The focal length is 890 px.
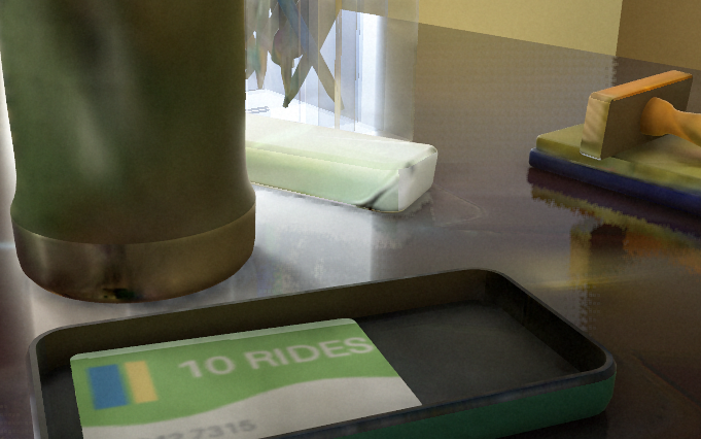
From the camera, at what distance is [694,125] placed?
15.55 inches

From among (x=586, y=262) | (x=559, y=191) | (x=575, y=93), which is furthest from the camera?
(x=575, y=93)

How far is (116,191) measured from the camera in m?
0.27

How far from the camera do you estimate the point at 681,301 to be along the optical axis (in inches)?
11.86

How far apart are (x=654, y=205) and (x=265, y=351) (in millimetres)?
216

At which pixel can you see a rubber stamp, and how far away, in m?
(604, 132), 0.389 m

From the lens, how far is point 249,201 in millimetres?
310

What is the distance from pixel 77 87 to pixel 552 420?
16.4 cm

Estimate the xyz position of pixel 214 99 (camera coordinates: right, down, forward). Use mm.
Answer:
(-43, -38, 280)

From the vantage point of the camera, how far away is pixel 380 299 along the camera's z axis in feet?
0.91

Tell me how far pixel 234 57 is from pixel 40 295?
10.2 cm

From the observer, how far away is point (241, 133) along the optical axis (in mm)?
301

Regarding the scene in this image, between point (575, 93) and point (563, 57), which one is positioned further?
point (563, 57)

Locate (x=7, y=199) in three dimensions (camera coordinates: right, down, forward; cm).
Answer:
(-14.8, -0.9, 38.2)

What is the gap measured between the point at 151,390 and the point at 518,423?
3.68 inches

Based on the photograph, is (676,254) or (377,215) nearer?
(676,254)

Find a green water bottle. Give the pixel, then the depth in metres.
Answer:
(116, 38), 0.257 metres

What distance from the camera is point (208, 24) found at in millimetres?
270

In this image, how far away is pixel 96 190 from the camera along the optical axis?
0.27 meters
